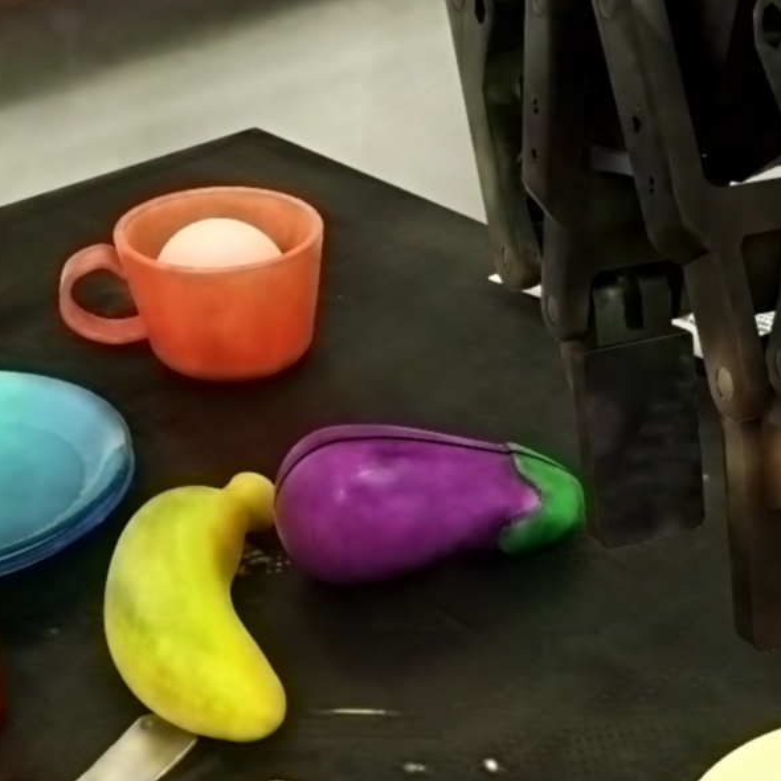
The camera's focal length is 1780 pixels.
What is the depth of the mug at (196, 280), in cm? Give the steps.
Physical span ≈ 7.2 cm
Edges: (63, 267), (317, 293)
Apparent span = sqrt((317 - 63)^2 + (293 - 267)^2) = 255 px
Depth = focal length * physical span / apparent span = 1780 * 7.2 / 255 = 50.3 cm
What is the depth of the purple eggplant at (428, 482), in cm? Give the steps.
Physical span ≈ 3.2 cm
Edges: (428, 431), (428, 563)
Apparent span = 563 - 431 = 132 px
Depth = focal length * physical span / apparent span = 1780 * 3.2 / 132 = 43.2 cm
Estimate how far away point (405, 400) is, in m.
0.518
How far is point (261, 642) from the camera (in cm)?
42.2
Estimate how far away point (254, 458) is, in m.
0.490
